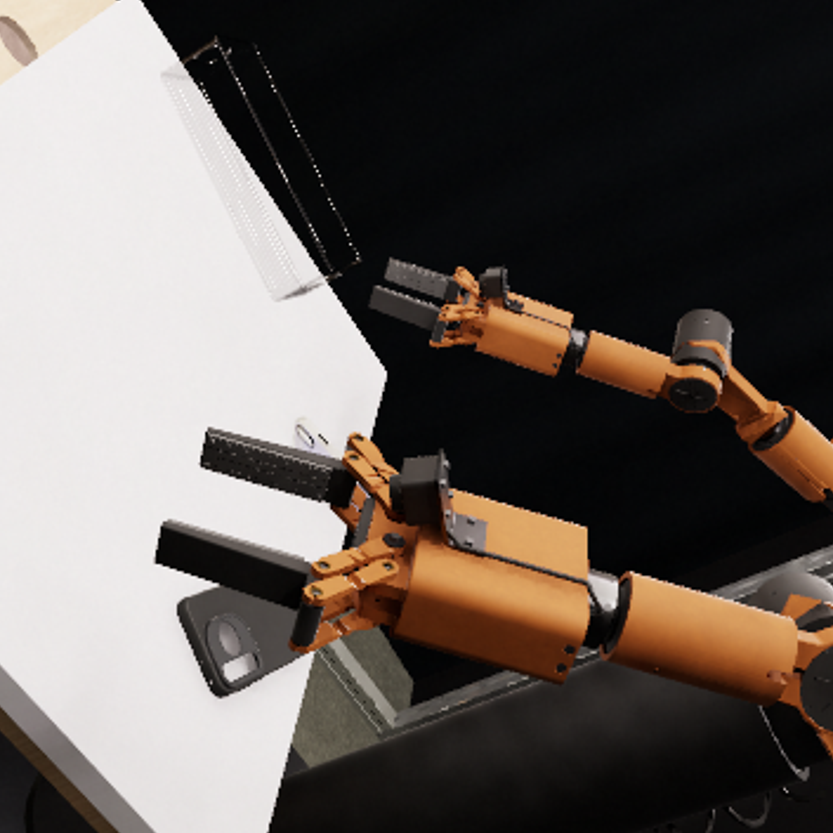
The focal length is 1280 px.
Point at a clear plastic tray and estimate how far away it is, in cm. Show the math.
Location: (277, 199)
Opposite edges: (200, 47), (320, 287)
Size in the image = sqrt((320 - 200)**2 + (287 - 47)**2) = 268 px
Real size ~ 26.1 cm
Depth = focal length * real size / size in the image = 1280 * 26.1 / 268 = 124.7 cm
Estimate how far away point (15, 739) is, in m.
0.787
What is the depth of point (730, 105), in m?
2.206
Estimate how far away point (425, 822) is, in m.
1.153
